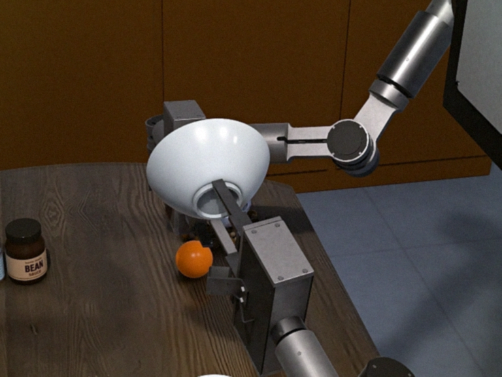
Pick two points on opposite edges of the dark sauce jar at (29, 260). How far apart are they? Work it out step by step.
Physical size ~ 5.9 cm
Edges: (6, 262), (46, 259)
Apparent size = sqrt((46 - 6)**2 + (262 - 259)**2) = 40 px
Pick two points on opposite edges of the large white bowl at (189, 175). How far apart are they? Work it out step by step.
Physical size ~ 12.4 cm
Edges: (160, 141), (257, 190)
Apparent size = sqrt((257 - 160)**2 + (190 - 141)**2) = 109 px
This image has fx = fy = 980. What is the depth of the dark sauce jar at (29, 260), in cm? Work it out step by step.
Distance from the camera = focal length * physical size / apparent size = 980 * 5.9 / 40 = 144.6 cm
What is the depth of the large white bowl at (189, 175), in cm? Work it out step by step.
Distance from the camera = focal length * physical size / apparent size = 980 * 12.4 / 109 = 111.5 cm
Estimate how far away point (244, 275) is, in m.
0.995
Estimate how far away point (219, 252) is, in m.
1.592
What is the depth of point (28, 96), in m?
2.776
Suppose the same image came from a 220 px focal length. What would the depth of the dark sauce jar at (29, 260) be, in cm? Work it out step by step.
Distance from the camera = focal length * physical size / apparent size = 220 * 5.9 / 40 = 32.5 cm
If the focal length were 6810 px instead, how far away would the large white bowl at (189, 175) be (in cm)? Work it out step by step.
Distance from the camera = focal length * physical size / apparent size = 6810 * 12.4 / 109 = 774.7 cm
